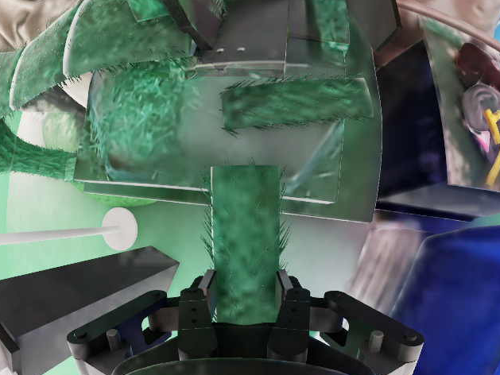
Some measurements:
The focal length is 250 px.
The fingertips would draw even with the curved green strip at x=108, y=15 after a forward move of 2.9 centimetres.
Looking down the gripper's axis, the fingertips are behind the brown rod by 3.1 centimetres.
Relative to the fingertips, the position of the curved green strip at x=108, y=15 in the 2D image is higher.
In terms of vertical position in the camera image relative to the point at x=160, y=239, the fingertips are further down.
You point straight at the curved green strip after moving 13.7 centimetres to the left and 24.6 centimetres up.
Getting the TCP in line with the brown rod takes 18.5 centimetres to the right and 28.2 centimetres up.
